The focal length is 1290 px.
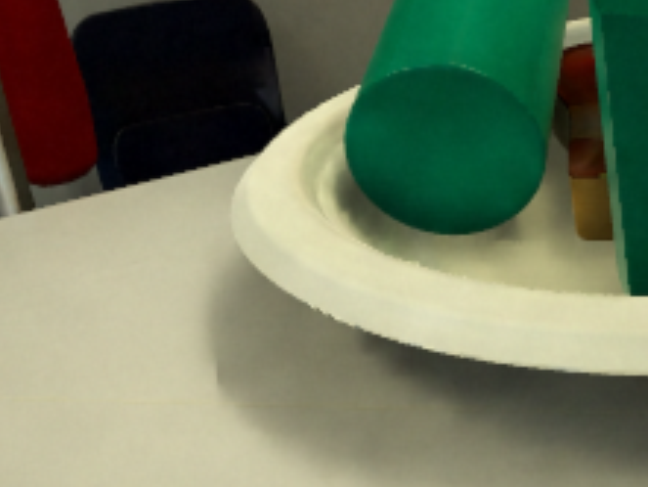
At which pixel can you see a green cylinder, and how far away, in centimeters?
(473, 22), 18.8 centimeters

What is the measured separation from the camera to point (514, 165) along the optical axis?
18.4cm

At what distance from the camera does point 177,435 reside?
6.39 inches

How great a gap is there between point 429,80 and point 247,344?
1.73 inches

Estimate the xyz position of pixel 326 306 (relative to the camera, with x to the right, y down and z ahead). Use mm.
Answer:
(1, 7, 149)

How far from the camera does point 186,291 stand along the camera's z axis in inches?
7.99

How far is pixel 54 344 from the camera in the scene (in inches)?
7.65

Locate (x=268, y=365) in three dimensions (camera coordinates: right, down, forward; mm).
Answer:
(-7, 16, 175)

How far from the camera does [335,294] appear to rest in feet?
0.488

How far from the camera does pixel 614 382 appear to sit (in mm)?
152

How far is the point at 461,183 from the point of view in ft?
0.618

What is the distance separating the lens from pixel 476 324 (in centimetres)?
13.4

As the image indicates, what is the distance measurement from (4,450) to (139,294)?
0.043 m
